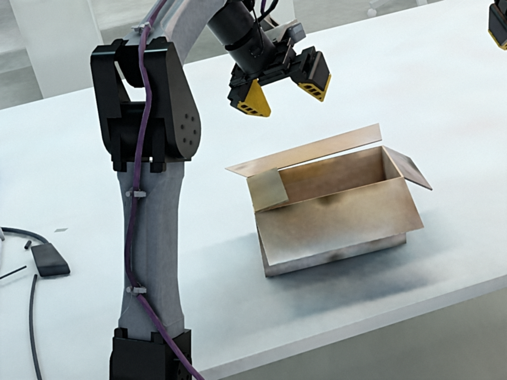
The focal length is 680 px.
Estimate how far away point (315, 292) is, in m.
1.02
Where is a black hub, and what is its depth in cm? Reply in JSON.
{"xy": [54, 263], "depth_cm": 115.9}
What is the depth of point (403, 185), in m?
1.01
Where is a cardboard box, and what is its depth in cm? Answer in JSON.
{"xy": [359, 207], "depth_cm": 99.4}
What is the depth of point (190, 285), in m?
1.08
